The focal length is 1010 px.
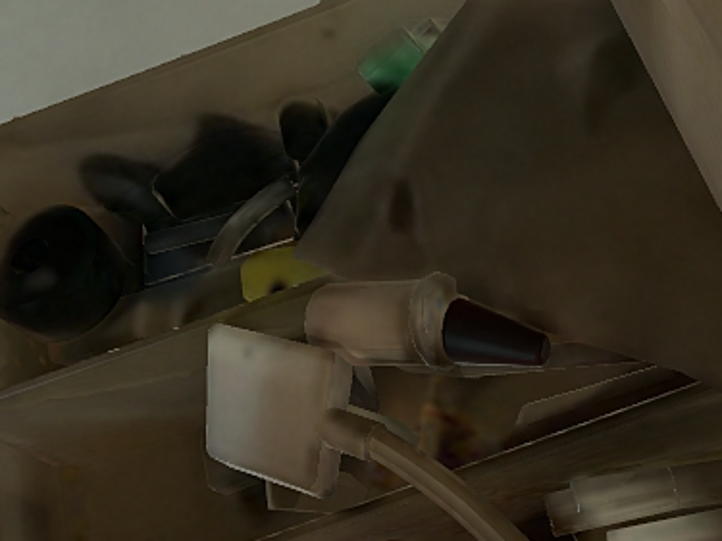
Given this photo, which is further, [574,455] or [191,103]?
[191,103]

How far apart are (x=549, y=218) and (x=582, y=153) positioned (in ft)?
0.037

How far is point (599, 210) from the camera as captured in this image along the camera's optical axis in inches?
5.60

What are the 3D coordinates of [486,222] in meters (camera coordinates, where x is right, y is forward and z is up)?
(0.018, 0.147, 0.007)

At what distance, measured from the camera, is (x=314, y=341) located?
148mm

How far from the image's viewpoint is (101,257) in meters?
0.193

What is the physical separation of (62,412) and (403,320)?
6.6cm

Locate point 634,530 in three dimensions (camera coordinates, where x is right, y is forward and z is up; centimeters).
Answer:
(3.7, 13.4, -3.5)

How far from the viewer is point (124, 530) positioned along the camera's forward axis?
7.23 inches

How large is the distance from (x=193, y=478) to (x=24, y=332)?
0.044 metres

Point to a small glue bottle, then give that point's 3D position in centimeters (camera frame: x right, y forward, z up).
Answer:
(428, 330), at (0.9, 13.8, -0.8)

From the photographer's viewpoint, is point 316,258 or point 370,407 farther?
point 370,407

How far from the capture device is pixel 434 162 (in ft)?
0.502

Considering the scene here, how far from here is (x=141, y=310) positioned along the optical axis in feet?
0.658

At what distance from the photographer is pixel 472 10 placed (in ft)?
0.552

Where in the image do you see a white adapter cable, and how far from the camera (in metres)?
(280, 405), 0.145 metres

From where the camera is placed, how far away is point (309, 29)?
0.184 metres

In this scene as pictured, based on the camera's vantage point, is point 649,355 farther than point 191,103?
No

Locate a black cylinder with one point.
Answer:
(58, 264)

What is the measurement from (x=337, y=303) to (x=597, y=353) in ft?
0.127
